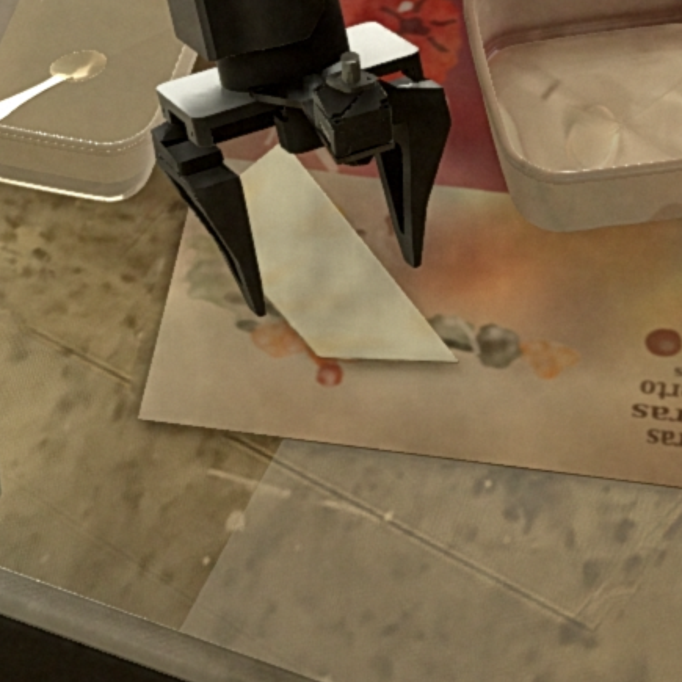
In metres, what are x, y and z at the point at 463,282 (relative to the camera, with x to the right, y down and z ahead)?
(0.054, -0.026, 1.528)

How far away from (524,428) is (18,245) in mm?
247

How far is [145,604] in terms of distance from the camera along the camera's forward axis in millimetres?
1426

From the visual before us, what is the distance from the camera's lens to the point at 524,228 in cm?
154.8

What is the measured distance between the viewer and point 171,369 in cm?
150.0

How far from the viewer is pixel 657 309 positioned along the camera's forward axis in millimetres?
1518

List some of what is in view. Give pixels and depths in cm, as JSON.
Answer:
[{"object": "flat pale slab", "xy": [293, 223], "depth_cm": 154.8}]

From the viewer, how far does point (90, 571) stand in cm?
143.7

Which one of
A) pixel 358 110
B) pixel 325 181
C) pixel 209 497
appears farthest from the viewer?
pixel 325 181

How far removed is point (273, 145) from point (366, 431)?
0.168 m

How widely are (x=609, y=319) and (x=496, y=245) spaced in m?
0.064

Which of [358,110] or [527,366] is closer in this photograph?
[358,110]

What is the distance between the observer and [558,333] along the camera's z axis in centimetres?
151.0

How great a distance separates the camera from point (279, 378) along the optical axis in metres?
1.496

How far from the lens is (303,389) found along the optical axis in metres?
1.492

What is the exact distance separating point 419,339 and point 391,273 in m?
0.041

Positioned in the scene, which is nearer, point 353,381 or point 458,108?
point 353,381

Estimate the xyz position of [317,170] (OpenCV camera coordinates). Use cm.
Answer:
(-1.1, -7.8, 157.0)
